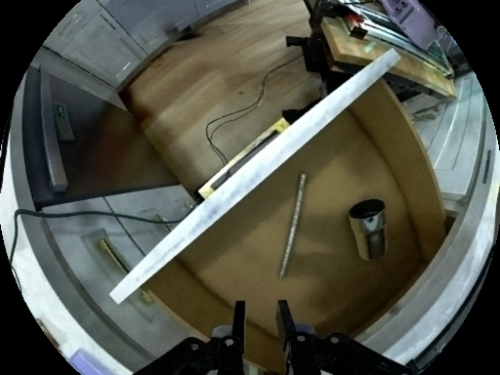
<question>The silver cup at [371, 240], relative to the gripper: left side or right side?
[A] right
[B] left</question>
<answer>A</answer>
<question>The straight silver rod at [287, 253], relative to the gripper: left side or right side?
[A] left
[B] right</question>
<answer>B</answer>
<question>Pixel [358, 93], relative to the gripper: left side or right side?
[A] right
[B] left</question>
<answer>A</answer>
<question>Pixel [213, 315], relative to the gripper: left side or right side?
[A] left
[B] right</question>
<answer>A</answer>
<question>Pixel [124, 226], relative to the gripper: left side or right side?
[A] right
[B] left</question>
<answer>B</answer>
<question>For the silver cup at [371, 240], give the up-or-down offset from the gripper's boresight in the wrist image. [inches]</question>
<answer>up 0.1 inches</answer>
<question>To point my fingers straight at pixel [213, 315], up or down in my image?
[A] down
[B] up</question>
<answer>A</answer>
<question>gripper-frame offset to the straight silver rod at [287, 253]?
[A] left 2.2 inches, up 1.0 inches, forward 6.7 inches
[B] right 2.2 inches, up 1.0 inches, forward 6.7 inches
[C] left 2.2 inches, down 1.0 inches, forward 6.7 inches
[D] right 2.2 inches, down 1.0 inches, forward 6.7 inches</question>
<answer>D</answer>
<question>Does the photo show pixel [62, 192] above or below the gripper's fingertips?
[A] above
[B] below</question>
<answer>A</answer>
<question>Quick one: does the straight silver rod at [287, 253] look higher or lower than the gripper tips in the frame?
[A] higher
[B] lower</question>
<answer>A</answer>
